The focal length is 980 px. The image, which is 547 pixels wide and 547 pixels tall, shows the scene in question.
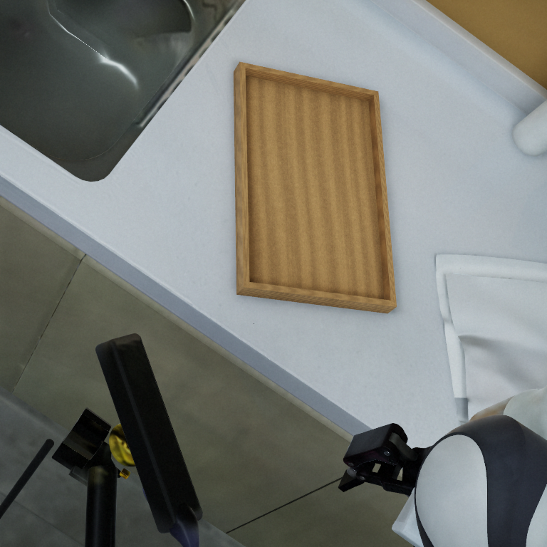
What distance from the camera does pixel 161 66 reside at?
1460 mm

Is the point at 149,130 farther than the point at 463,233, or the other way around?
the point at 463,233

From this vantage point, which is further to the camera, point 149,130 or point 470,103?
point 470,103

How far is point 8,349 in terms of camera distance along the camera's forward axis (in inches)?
63.03

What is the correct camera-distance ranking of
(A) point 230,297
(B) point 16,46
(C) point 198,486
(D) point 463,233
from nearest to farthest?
(A) point 230,297 < (D) point 463,233 < (B) point 16,46 < (C) point 198,486

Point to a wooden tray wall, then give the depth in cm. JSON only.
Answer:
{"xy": [387, 266], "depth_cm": 128.0}

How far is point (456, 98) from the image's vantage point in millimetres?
1479

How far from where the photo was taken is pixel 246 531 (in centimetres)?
174.6

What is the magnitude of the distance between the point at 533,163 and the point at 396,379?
45.5cm

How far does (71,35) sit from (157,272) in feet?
1.712

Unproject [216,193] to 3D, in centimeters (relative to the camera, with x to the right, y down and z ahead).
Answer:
(-7.2, -10.3, 125.2)

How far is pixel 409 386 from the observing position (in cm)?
124.8

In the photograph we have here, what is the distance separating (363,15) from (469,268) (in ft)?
1.383

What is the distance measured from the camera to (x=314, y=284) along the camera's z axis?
1.244 meters

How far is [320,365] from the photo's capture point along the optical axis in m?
1.212

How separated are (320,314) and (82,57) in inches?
23.10

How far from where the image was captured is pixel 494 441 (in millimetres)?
590

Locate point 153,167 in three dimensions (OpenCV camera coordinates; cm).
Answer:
(-15.1, -13.4, 123.2)
